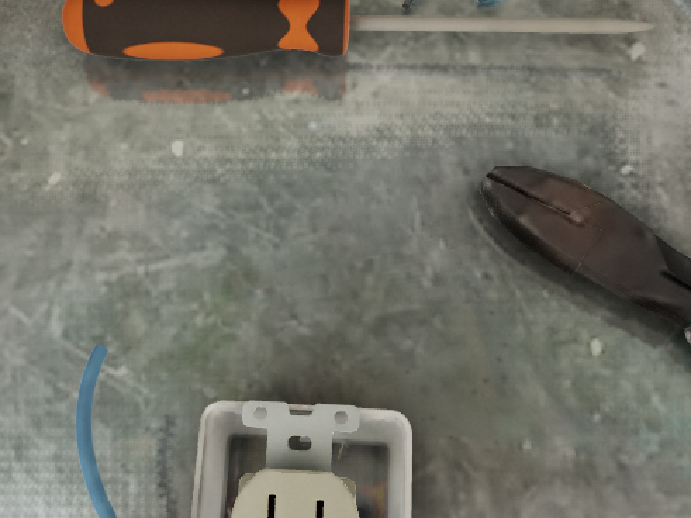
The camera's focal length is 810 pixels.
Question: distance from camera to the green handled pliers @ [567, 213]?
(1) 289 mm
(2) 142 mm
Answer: 1

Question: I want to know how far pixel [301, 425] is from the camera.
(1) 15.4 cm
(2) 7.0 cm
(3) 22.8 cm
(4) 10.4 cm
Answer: 3

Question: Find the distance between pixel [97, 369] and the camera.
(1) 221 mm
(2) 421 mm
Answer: 1

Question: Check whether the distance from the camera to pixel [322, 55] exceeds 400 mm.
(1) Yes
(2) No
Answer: 2

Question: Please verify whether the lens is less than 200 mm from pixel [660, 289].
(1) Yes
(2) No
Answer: 2

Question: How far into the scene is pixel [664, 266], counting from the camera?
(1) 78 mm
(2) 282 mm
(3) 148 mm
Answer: 2

